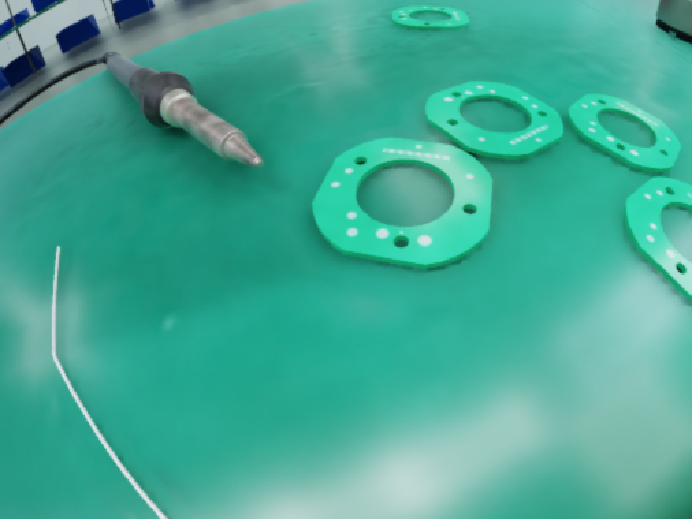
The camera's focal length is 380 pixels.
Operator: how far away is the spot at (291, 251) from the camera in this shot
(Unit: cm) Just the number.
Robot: 8.2
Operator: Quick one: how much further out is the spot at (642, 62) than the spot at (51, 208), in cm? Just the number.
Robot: 2.5
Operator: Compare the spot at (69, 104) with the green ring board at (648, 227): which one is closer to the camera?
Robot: green ring board at (648, 227)
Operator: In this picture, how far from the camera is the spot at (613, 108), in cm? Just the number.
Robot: 10.1
